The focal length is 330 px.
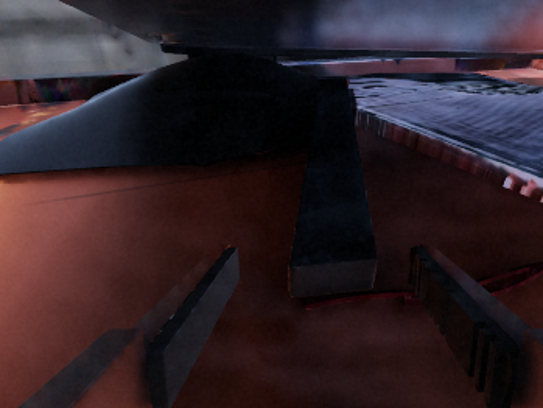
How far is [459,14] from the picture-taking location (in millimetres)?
173

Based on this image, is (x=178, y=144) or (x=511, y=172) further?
(x=178, y=144)

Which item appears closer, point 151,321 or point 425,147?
point 151,321

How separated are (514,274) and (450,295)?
0.070 metres

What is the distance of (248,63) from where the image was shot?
11.47 inches

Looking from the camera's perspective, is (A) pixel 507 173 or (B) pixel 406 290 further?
(A) pixel 507 173

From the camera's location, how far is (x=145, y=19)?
0.208 m

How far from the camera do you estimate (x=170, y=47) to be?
0.337 meters

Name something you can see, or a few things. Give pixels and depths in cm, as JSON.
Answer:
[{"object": "thin red strand", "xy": [378, 295], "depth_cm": 11.1}, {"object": "dark rectangular block", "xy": [338, 235], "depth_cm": 11.9}, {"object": "flat grey slab", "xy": [472, 83], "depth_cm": 29.9}, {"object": "dark flat sheet", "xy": [165, 105], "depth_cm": 23.5}]

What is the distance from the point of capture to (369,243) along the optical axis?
11.4 cm

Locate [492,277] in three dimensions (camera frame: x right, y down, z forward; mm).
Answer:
(82, 27, 113)

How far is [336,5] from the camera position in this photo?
16.1 centimetres

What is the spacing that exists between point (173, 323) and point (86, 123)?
20.6 cm

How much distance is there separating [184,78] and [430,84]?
0.223 meters

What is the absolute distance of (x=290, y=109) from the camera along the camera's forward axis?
24.5cm

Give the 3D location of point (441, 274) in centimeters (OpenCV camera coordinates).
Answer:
(4.4, 1.8, 8.0)

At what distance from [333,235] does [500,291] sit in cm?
6.2

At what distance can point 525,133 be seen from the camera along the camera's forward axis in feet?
0.665
